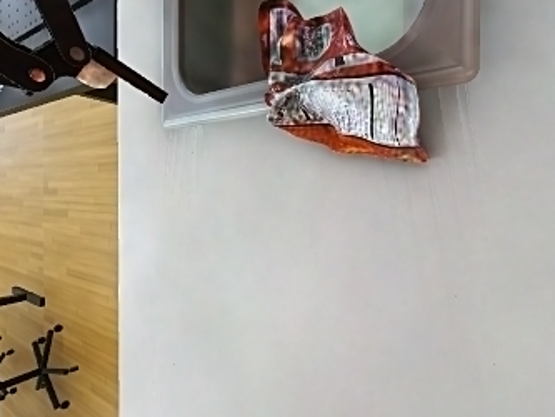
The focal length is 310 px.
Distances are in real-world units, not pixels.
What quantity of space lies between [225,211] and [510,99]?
11.20 inches

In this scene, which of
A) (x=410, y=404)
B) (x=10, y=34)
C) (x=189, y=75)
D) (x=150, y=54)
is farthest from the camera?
(x=10, y=34)

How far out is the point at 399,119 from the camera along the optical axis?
20.9cm

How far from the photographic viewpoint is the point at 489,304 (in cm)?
20.4

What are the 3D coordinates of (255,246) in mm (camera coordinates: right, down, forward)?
(-18, 39, 336)

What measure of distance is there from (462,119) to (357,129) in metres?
0.076

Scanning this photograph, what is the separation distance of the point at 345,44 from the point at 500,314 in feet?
0.713

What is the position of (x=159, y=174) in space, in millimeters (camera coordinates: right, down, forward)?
(-151, -47, 437)

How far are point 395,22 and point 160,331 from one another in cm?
48.9

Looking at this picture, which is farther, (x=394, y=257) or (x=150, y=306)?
(x=150, y=306)

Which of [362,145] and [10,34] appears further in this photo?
[10,34]

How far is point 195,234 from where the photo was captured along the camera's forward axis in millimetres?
395

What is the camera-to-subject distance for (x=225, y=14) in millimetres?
453

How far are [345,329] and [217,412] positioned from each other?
21.1 centimetres

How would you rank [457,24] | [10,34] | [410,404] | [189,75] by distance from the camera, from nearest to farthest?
[457,24], [410,404], [189,75], [10,34]

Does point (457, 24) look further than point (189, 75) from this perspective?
No

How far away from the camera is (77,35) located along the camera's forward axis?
150 mm

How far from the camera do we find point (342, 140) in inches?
9.94

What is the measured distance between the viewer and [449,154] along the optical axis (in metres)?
0.216

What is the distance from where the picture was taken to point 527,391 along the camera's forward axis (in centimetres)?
19.2

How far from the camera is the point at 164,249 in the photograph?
17.11 inches

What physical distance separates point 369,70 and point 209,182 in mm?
232

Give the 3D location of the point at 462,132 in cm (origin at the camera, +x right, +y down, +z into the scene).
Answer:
(13.8, -5.6, 21.0)
